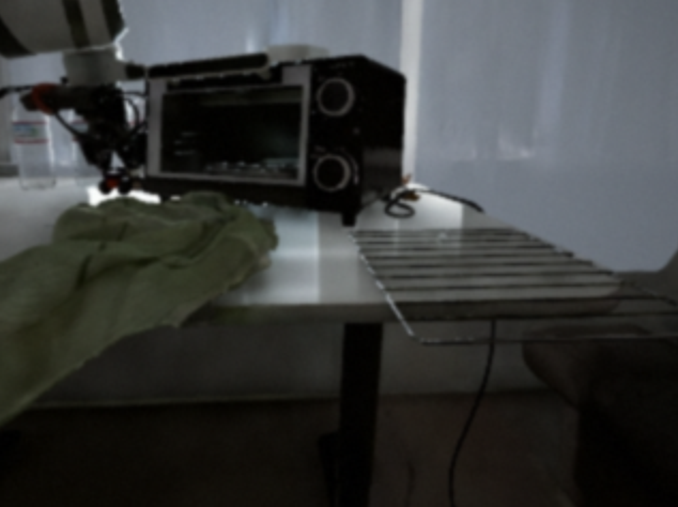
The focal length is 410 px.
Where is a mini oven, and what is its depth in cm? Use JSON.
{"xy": [268, 159], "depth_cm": 53.5}
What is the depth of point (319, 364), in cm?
129.7
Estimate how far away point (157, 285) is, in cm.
28.0
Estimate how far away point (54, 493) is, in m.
0.982
